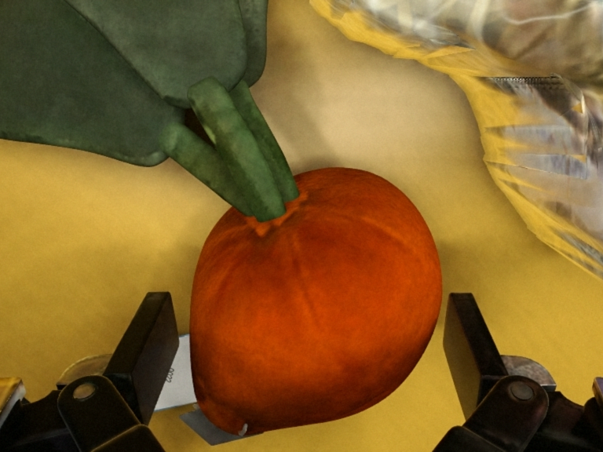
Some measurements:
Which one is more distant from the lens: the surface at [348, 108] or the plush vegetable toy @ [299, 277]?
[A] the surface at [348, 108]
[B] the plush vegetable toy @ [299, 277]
[A] the surface at [348, 108]

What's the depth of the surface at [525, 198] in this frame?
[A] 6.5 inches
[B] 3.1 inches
[A] 6.5 inches

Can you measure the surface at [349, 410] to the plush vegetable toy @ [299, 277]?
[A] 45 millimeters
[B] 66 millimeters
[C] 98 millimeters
[A] 45 millimeters

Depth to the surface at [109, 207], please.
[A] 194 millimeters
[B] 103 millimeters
[A] 194 millimeters

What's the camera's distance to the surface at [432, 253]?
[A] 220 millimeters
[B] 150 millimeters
[B] 150 millimeters

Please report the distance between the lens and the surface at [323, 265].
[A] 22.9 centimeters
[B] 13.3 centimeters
[B] 13.3 centimeters

